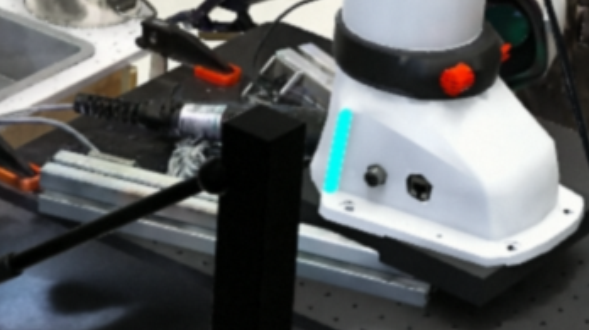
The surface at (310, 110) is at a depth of 208 cm.
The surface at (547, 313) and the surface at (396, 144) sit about 18 cm from each other.
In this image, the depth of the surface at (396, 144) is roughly 189 cm.
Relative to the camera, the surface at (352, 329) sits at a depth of 189 cm.
